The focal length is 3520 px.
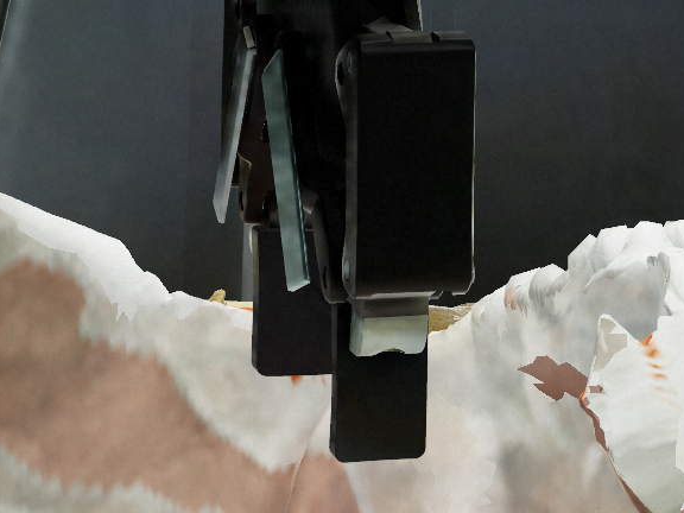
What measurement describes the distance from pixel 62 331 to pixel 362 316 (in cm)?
17.2

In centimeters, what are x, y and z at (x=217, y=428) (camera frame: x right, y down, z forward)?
(-3.4, 4.8, 97.5)

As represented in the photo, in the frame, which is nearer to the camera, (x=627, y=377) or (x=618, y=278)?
(x=627, y=377)

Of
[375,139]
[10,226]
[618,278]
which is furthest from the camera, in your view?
[10,226]

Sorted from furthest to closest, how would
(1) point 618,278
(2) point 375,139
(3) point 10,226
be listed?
(3) point 10,226 → (1) point 618,278 → (2) point 375,139

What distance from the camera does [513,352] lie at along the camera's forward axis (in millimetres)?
933

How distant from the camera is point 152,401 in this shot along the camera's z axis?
3.196 ft

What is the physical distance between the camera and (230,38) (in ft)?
2.958

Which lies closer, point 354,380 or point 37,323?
point 354,380

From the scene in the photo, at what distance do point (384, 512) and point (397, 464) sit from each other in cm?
1.3

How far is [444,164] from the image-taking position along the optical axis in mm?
783

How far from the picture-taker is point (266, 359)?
2.946 feet

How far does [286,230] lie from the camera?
0.812m

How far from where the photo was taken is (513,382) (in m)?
0.951

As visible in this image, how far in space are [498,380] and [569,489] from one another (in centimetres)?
3.7

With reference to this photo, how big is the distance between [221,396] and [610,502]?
114mm

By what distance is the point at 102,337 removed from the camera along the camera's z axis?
95.3 centimetres

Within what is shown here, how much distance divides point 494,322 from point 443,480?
4.6 centimetres

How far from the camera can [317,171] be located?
811 millimetres

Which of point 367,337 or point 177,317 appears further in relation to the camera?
point 177,317

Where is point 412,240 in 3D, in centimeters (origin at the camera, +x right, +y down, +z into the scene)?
(1.6, -0.4, 78.4)

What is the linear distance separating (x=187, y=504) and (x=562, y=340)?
0.140 metres

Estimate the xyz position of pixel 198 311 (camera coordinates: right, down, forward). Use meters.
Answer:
(-0.039, 0.015, 0.959)
